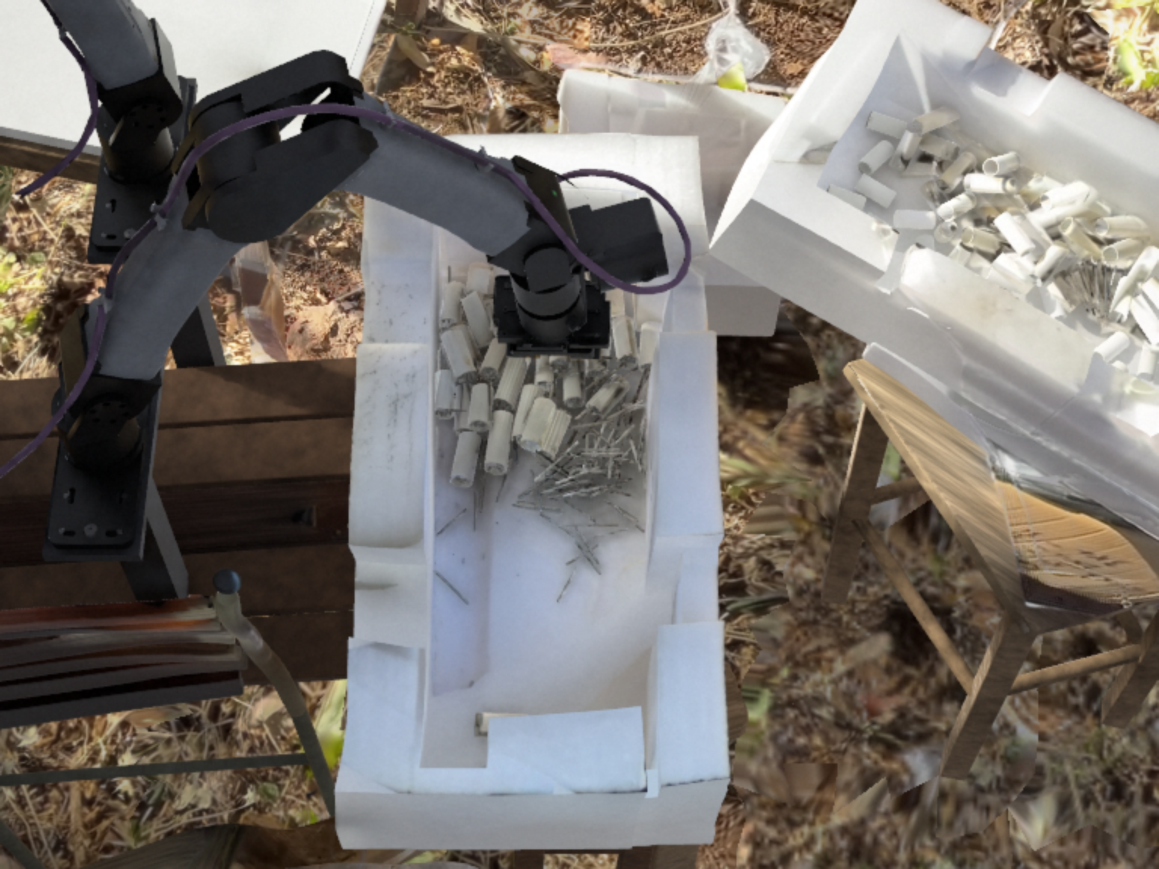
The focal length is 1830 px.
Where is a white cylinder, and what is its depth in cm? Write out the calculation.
Position in the image: (542, 424)
Edges: (528, 450), (547, 398)
Size in pixels = √((547 − 528)² + (450 − 398)²) = 55 px
Physical size ≈ 5.0 cm
Distance = focal length × physical size / size in pixels = 1830 × 5.0 / 55 = 166.4 cm
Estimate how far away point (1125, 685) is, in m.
2.435
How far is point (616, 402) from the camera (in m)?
1.681
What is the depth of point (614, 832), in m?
1.474
